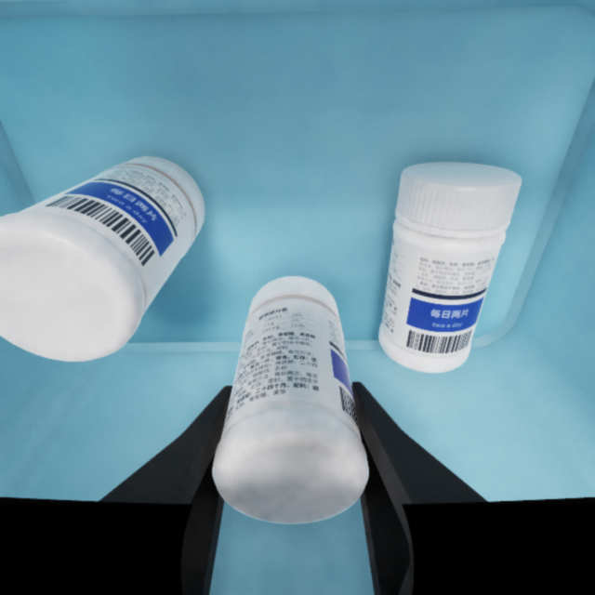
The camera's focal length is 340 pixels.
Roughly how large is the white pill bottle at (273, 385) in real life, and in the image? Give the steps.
Actual size: about 7.9 cm
Opposite edges: (258, 302), (300, 523)
Apparent size = sqrt((300 - 258)^2 + (523 - 302)^2) = 225 px
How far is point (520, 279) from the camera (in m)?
0.186
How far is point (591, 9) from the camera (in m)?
0.126
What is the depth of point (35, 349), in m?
0.099
